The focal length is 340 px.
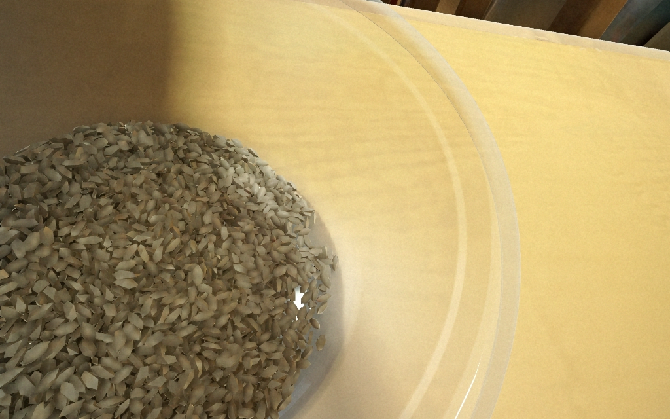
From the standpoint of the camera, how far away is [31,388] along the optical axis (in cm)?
7.9

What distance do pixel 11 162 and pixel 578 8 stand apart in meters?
0.416

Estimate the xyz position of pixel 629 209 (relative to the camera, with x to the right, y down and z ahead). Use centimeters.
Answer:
(16.2, 0.0, 18.9)

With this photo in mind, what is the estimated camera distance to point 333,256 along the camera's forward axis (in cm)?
12.8

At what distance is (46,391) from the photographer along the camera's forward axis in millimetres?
80

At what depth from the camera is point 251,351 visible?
102 mm

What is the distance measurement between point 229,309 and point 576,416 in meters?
0.130

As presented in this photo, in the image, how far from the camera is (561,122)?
0.216m

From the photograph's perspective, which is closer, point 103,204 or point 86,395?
point 86,395

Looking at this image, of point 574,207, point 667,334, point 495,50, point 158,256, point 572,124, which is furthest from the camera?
point 495,50

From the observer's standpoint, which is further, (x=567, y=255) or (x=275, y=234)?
(x=567, y=255)

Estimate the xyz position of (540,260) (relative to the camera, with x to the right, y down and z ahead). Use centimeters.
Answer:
(9.4, 2.3, 15.7)

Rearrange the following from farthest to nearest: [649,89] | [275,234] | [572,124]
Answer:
[649,89]
[572,124]
[275,234]

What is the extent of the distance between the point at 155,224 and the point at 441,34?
0.727 ft

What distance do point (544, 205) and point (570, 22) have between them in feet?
0.822

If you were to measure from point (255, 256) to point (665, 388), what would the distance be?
171mm

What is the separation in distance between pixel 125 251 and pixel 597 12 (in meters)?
0.399

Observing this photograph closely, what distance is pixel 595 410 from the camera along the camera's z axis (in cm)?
12.7

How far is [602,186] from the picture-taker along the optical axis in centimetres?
19.4

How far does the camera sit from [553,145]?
0.663ft

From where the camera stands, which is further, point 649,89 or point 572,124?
point 649,89

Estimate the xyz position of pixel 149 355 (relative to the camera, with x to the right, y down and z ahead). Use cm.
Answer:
(-5.0, 4.0, 9.3)

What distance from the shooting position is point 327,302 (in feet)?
0.396
